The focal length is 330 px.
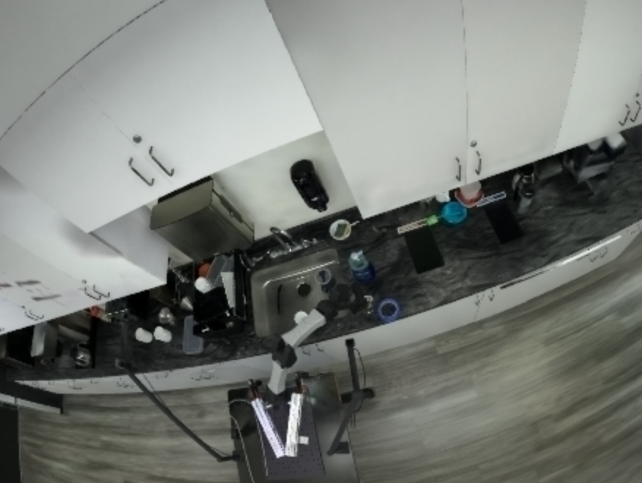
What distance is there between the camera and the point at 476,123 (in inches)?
36.32

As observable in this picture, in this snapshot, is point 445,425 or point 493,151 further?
point 445,425

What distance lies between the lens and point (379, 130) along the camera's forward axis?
906mm

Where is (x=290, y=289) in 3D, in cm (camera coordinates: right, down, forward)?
(-18.1, 27.9, 194.4)

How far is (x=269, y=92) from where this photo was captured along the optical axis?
0.743 metres

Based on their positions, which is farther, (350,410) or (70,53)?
(350,410)

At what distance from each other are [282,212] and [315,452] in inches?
46.72

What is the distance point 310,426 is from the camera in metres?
1.395

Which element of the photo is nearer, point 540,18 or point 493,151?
point 540,18

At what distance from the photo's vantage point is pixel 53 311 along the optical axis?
159.6 cm

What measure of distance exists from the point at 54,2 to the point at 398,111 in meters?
0.912

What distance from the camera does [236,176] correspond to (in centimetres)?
142.2

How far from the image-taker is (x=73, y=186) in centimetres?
85.9

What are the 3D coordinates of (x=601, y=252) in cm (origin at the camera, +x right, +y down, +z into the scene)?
(171.1, 10.9, 153.9)

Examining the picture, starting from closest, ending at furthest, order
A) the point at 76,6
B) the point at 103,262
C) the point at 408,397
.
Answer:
the point at 76,6, the point at 103,262, the point at 408,397

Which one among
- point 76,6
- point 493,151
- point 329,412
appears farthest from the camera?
point 329,412

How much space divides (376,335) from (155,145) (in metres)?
1.443

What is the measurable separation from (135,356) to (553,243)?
254.9cm

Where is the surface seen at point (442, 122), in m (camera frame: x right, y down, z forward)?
(0.360, -0.353, 0.904)

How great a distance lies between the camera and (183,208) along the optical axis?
1312 mm

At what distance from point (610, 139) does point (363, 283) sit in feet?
4.834

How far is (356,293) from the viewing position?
53.63 inches

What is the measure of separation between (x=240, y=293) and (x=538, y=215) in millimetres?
1626
